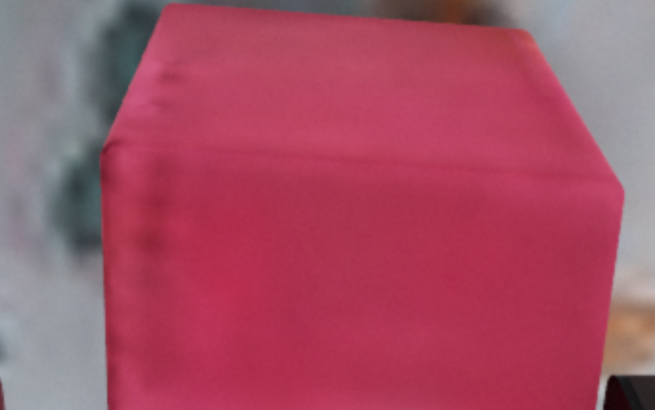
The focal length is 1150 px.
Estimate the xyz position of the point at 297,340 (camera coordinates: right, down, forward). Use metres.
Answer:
(-0.004, 0.019, 0.160)

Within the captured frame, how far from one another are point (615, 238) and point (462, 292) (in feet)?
0.07

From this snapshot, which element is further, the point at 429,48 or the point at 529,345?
the point at 429,48

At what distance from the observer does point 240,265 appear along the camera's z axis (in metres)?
0.15

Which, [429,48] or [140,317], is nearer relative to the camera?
[140,317]

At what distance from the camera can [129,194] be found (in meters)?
0.15

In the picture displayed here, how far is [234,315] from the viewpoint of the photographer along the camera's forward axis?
6.23 inches

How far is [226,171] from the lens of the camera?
149mm

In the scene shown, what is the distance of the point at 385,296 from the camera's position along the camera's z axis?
15.8 centimetres

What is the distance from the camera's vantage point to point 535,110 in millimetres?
174

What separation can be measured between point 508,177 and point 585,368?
0.03 metres

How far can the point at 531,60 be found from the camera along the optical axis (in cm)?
19.7

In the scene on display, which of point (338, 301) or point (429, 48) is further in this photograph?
point (429, 48)

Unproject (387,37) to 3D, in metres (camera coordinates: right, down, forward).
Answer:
(0.011, -0.030, 0.202)

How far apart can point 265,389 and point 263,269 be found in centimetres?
2.0

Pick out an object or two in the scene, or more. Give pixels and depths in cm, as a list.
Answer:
- pink cube (332,294): 15.7 cm

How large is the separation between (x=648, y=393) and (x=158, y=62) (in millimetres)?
87

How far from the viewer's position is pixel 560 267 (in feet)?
0.51
